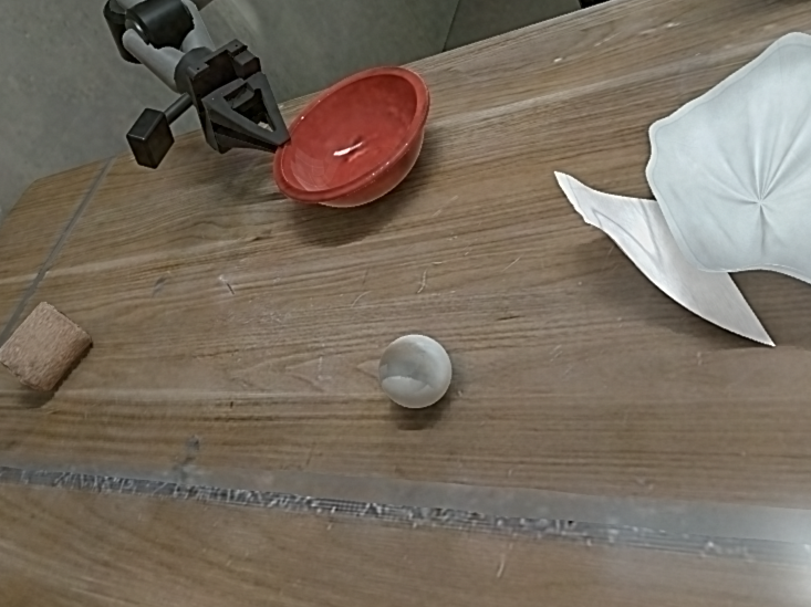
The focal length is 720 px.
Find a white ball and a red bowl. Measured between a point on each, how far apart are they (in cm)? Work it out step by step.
White ball: at (413, 366), depth ~ 45.3 cm
Red bowl: at (328, 161), depth ~ 70.4 cm
Gap across the image ~ 18.4 cm
Depth gap = 70.4 - 45.3 = 25.1 cm
Total distance = sqrt(gap across the image**2 + depth gap**2) = sqrt(18.4**2 + 25.1**2) = 31.1 cm
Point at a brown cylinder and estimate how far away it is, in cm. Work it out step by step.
Position in the image: (53, 330)
Edges: (18, 378), (69, 318)
Apparent span = sqrt((69 - 18)**2 + (378 - 318)**2) = 79 px
Physical span ~ 7.6 cm
Distance from the camera = focal length * physical span / apparent span = 720 * 7.6 / 79 = 69.3 cm
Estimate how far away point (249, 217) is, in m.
0.751
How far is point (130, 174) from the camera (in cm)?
98.6
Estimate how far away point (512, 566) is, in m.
0.391
